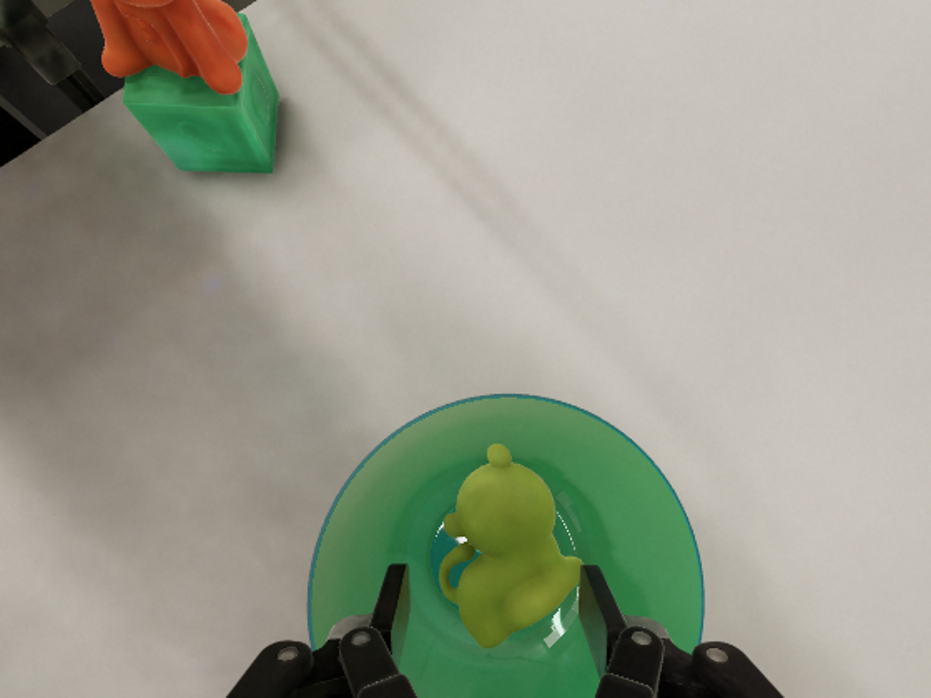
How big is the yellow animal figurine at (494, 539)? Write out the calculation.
Actual size ~ 7.1 cm
Endpoints: (460, 488), (546, 616)
Size in pixels = sqrt((546 - 460)**2 + (616 - 488)**2) = 154 px
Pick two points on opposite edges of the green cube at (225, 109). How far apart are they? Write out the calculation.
Actual size ~ 7.4 cm
Endpoints: (159, 147), (274, 82)
Size in pixels = sqrt((274 - 159)**2 + (147 - 82)**2) = 132 px
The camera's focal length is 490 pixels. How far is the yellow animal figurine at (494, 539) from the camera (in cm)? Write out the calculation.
Distance from the camera = focal length * actual size / size in pixels = 490 * 7.1 / 154 = 22.6 cm
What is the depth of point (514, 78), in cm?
31.2
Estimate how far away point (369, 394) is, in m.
0.275
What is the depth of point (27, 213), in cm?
27.7
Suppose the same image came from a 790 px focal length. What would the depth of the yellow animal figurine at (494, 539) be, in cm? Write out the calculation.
Distance from the camera = focal length * actual size / size in pixels = 790 * 7.1 / 154 = 36.4 cm
